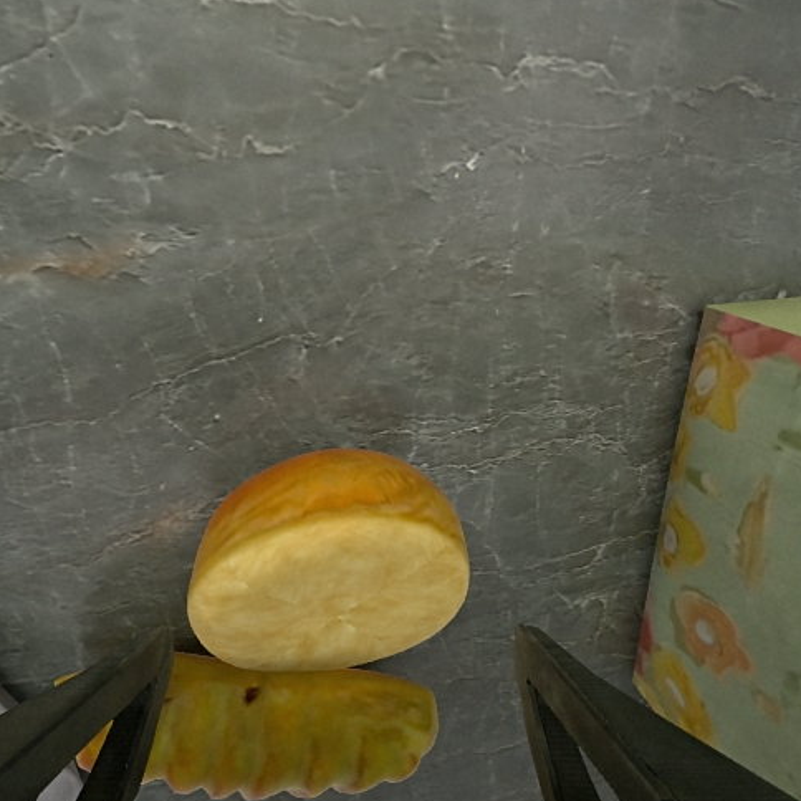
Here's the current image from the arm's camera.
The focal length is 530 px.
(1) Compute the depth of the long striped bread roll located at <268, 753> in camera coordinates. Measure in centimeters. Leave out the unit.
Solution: 17.6
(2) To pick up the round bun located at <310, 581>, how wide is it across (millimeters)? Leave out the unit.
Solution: 87
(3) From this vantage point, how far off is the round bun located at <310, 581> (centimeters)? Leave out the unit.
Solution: 15.6
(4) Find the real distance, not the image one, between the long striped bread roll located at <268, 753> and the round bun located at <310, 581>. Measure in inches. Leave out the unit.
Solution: 2.8
